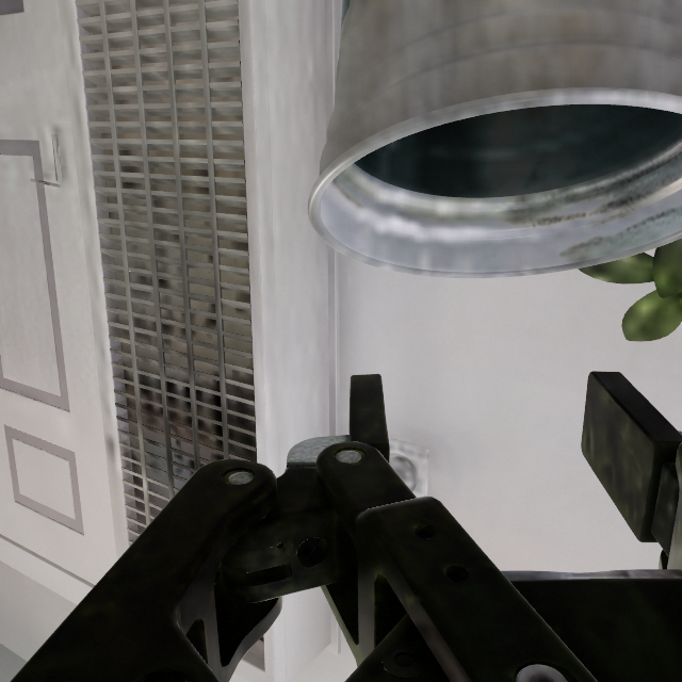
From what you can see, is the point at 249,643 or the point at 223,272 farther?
the point at 223,272

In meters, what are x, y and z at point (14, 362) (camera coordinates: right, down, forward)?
(-0.781, 0.052, 1.727)

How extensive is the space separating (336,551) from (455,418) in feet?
3.157

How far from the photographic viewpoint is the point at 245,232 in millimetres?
1023

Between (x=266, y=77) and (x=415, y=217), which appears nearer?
(x=415, y=217)

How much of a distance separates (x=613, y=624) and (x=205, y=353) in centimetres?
107.1

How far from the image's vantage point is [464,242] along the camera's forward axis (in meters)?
0.211

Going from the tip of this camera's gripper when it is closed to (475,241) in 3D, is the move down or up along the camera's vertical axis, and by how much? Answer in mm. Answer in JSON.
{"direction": "up", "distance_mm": 45}

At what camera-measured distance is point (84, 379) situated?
1.575 metres

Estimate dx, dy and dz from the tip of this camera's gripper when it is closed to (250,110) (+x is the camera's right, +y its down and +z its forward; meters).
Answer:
(-0.149, -0.315, 0.764)

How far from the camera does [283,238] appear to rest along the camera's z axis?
3.354 ft

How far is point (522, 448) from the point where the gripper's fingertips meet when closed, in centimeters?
88.2

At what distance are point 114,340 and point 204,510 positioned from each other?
1184 mm

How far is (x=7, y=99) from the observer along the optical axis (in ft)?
4.906

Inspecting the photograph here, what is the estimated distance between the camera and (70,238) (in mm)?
1484

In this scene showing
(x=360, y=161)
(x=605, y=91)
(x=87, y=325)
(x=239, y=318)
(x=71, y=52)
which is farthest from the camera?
(x=87, y=325)

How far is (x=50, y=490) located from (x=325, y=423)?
93.1cm

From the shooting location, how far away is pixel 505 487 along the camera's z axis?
104.5 centimetres

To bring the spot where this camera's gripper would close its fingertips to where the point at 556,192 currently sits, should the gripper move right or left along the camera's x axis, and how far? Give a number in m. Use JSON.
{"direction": "right", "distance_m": 0.029}

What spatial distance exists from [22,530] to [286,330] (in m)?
1.236

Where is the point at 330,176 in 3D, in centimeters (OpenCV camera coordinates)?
(-0.2, -3.2, 14.2)

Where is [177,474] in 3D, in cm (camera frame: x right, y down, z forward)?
(-28.1, 23.0, 124.2)

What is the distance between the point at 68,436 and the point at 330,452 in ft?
5.495

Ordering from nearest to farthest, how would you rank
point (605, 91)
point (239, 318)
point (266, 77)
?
point (605, 91) < point (266, 77) < point (239, 318)

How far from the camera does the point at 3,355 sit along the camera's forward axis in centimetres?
174.7

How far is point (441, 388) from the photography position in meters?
1.067

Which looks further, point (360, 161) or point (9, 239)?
point (9, 239)
